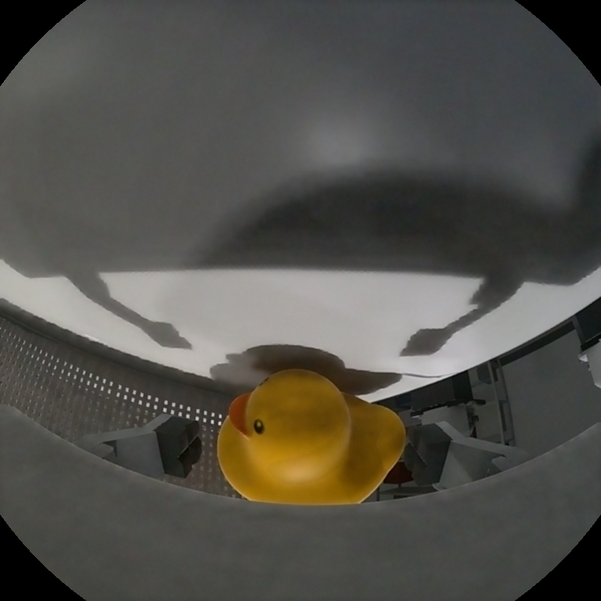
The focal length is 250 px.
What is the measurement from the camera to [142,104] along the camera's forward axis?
0.076 ft

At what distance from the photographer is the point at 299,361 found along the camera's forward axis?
0.315 ft

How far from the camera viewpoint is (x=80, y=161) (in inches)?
1.11

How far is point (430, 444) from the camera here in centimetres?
6.3

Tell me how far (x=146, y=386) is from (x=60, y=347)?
6.5 centimetres

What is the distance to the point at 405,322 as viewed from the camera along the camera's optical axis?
7.0 cm

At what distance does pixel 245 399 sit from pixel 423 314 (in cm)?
7.4

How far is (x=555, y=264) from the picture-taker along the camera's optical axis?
0.142ft

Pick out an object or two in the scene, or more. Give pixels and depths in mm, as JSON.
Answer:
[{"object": "yellow duck toy", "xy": [336, 461], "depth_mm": 86}]

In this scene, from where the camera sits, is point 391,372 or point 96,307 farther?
point 391,372

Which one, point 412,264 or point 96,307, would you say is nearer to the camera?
point 412,264

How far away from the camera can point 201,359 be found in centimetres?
10.2

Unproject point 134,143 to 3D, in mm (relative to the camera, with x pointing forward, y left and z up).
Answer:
(28, 26, 24)

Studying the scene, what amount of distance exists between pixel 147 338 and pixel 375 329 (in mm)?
84

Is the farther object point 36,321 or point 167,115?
point 36,321

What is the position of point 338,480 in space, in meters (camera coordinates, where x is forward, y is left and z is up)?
(0.087, -0.016, -0.075)

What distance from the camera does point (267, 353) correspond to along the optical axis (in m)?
0.09

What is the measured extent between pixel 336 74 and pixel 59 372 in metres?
0.18
